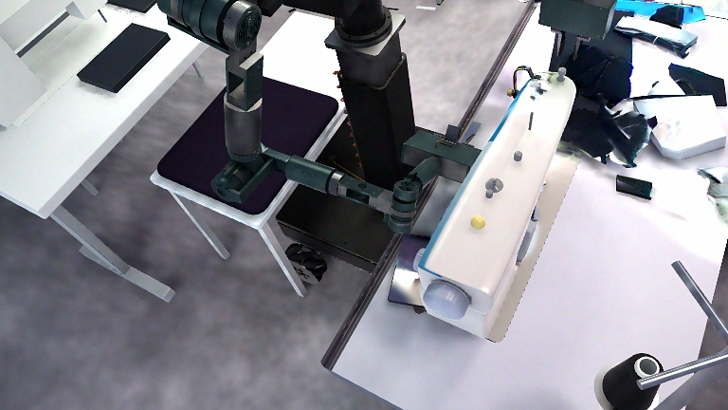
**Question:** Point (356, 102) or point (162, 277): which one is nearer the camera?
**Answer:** Point (356, 102)

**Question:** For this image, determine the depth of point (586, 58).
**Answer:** 1.31 m

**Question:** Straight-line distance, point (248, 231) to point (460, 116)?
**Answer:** 1.01 m

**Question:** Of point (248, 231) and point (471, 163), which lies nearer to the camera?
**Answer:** Point (471, 163)

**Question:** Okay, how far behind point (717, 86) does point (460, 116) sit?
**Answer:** 1.07 m

